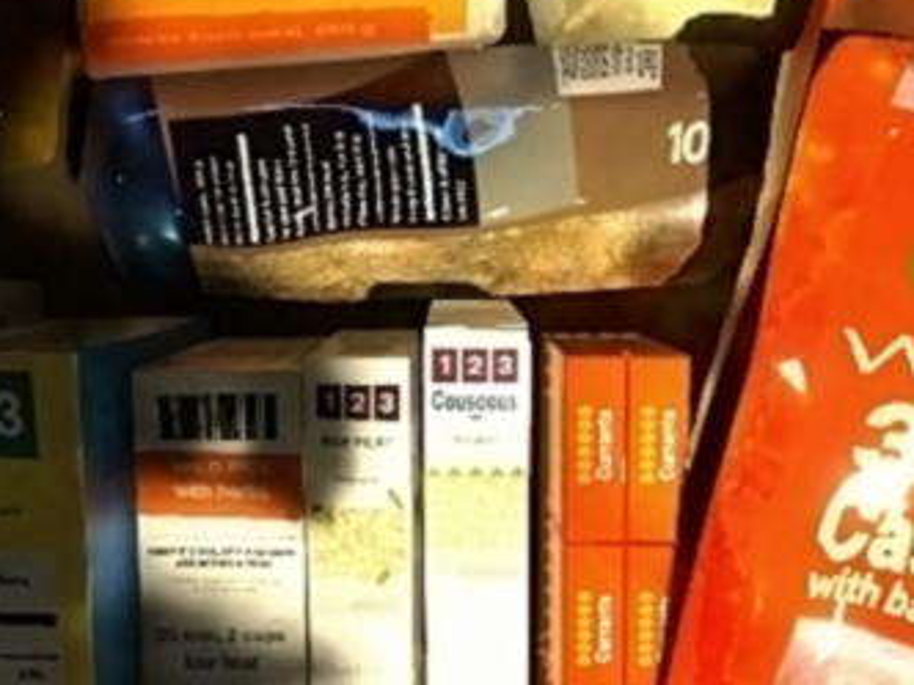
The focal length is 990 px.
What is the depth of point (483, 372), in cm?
25.7
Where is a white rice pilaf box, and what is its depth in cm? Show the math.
Position in the image: (375, 405)
Opposite edges: (308, 632), (420, 630)
Apparent size = √((420 − 308)² + (632 − 630)²) = 112 px
Actual size ≈ 3.2 cm
Distance from the camera = focal length × actual size ÷ apparent size = 990 × 3.2 ÷ 112 = 28.3 cm
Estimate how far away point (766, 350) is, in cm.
25.3
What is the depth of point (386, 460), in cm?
25.9
